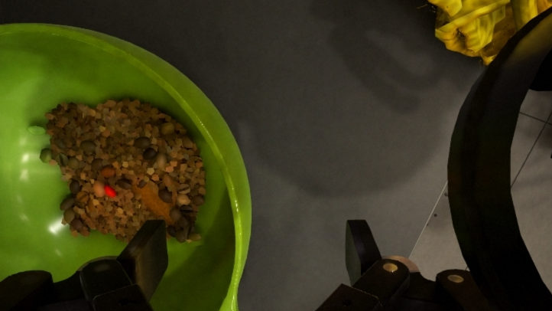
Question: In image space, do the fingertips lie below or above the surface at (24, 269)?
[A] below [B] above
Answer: B

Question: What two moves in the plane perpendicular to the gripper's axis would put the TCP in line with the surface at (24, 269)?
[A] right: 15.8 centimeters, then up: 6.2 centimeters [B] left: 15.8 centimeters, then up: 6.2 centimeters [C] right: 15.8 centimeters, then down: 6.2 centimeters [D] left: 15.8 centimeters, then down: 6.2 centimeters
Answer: D

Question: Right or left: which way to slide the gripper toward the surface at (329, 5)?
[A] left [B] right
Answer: B

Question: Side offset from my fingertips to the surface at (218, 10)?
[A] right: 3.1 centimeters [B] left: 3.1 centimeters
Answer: B

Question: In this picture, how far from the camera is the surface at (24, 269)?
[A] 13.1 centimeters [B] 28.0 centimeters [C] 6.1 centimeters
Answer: B

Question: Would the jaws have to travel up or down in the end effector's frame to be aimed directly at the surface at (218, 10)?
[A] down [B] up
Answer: B

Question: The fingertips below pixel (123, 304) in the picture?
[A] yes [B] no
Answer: B

